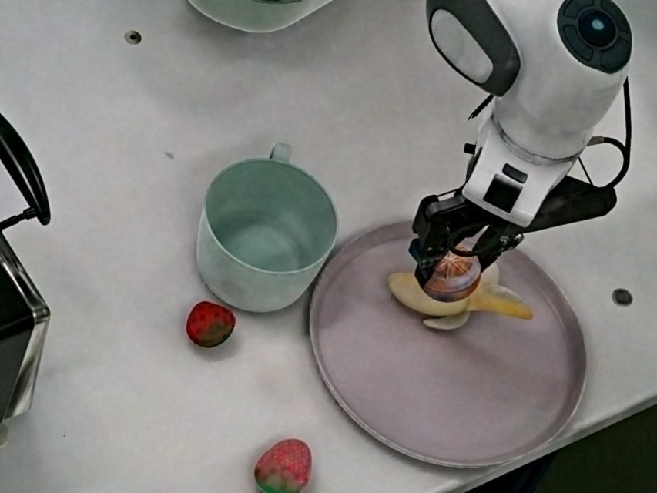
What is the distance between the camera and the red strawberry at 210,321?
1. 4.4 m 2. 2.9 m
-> 2
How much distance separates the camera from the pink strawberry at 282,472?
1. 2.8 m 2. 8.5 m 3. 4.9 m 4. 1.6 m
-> 1
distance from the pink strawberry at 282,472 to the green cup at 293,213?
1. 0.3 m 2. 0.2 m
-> 1
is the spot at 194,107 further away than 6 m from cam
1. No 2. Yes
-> 1
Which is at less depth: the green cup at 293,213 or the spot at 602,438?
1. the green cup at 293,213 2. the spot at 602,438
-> 1
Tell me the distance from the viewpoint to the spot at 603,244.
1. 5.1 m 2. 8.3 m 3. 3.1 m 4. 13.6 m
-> 3
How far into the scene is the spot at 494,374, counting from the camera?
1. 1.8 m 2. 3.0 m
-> 2
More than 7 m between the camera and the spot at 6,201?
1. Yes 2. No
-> 2
